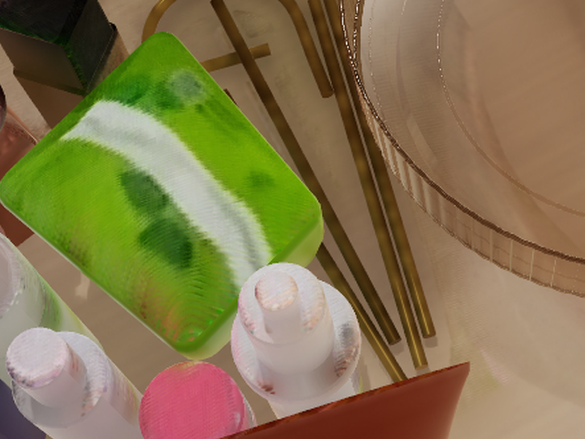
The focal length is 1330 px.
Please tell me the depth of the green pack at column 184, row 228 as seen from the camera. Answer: 45.8 centimetres
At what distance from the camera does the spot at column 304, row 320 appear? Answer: 40.3 centimetres
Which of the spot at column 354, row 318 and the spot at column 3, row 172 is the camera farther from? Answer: the spot at column 3, row 172
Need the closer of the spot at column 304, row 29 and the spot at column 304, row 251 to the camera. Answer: the spot at column 304, row 251
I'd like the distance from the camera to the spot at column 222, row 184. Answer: 46.5 centimetres
